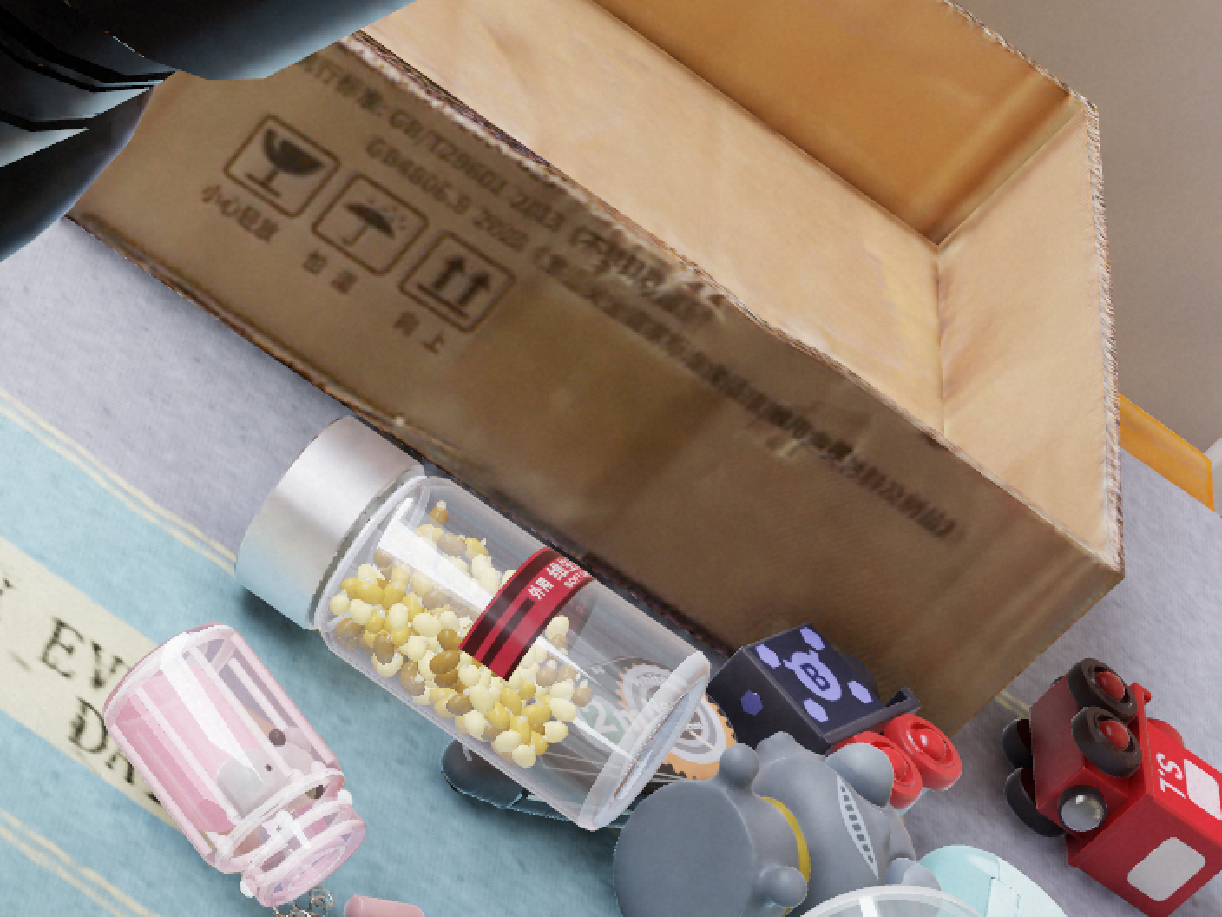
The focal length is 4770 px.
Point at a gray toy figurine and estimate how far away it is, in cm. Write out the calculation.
Position in the image: (794, 806)
Edges: (616, 894), (890, 798)
Size in pixels = sqrt((890 - 616)^2 + (894 - 798)^2) = 290 px
Real size ≈ 6.4 cm
Distance = focal length * real size / size in pixels = 4770 * 6.4 / 290 = 105.3 cm
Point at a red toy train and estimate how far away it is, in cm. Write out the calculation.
Position in the image: (1120, 768)
Edges: (1034, 702), (1207, 882)
Size in pixels = sqrt((1207 - 1034)^2 + (882 - 702)^2) = 250 px
Real size ≈ 6.1 cm
Distance = focal length * real size / size in pixels = 4770 * 6.1 / 250 = 116.4 cm
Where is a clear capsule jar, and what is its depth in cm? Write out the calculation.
Position in the image: (474, 612)
Edges: (356, 539), (666, 757)
Size in pixels = sqrt((666 - 356)^2 + (757 - 539)^2) = 379 px
Real size ≈ 8.0 cm
Distance = focal length * real size / size in pixels = 4770 * 8.0 / 379 = 100.7 cm
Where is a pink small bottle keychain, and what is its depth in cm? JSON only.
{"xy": [170, 707], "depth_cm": 91.0}
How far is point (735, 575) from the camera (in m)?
1.08
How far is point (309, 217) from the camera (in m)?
1.05
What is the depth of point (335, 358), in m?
1.07
